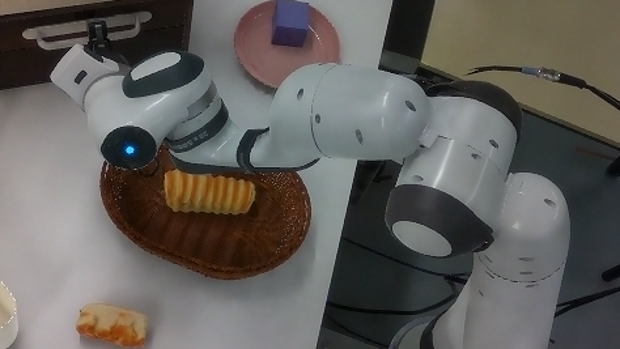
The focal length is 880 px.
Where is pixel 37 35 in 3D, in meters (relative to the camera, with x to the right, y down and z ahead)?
(-0.434, -0.221, 1.369)

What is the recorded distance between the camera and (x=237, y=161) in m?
1.166

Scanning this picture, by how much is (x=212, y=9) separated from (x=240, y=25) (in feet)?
0.247

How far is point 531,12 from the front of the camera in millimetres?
1871

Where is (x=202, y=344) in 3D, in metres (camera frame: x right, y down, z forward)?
(-0.170, 0.267, 1.380)

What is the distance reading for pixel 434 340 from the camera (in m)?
1.414

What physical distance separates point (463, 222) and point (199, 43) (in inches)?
32.05

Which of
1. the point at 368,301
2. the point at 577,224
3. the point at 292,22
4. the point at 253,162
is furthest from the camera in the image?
the point at 577,224

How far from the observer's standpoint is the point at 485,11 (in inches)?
72.87

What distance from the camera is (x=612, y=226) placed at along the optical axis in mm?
2509

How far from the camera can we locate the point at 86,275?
1391 mm

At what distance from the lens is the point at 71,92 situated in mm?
1206

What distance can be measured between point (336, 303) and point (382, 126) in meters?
1.347

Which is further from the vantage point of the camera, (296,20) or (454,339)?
(296,20)

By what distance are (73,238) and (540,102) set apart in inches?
37.28

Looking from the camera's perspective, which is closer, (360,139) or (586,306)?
(360,139)

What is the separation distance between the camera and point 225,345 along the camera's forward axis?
138.6 cm
